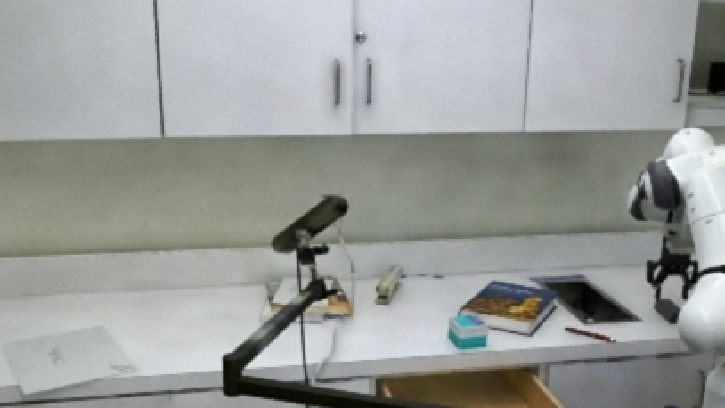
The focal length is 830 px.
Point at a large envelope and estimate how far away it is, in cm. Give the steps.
Location: (84, 355)
Opposite edges: (12, 369), (118, 346)
Span in the image = √((118 − 12)² + (369 − 346)²) = 108 px
Actual span ≈ 23.2 cm
Distance from the camera = focal length × actual span / span in the image = 830 × 23.2 / 108 = 178.3 cm
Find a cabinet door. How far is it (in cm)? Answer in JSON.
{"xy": [442, 54], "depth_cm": 202.2}
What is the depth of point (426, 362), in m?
1.940
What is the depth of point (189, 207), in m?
2.334
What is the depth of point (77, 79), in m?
1.876
